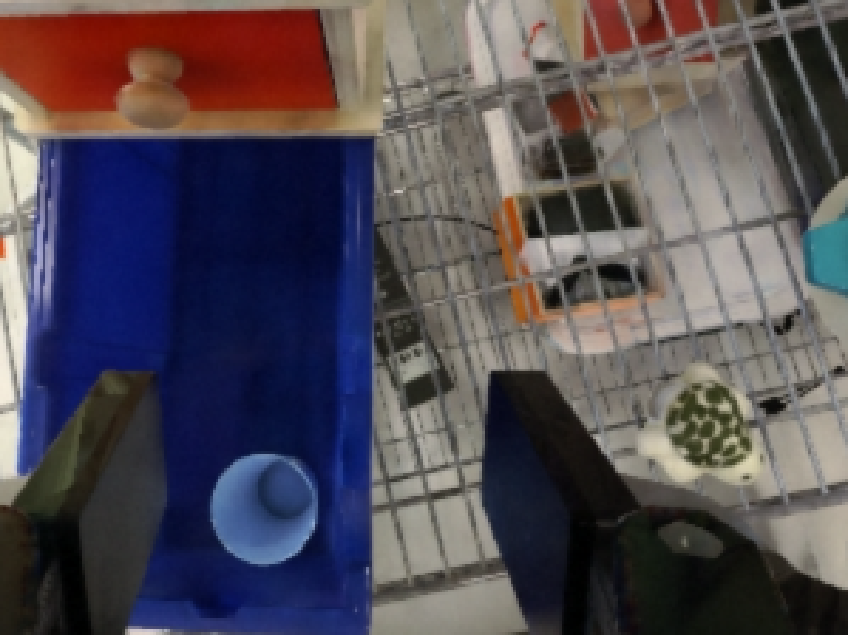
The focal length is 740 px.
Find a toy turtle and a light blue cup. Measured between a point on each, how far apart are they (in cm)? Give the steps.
Toy turtle: pixel (693, 420), depth ≈ 36.9 cm
Light blue cup: pixel (270, 497), depth ≈ 40.5 cm
Difference in the image plane ≈ 21.9 cm
Depth difference = 40.5 - 36.9 = 3.6 cm
Distance = sqrt(difference in the image plane^2 + depth difference^2) = sqrt(21.9^2 + 3.6^2) = 22.2 cm
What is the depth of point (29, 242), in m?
0.95
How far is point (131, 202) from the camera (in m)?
0.38
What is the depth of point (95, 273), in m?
0.34
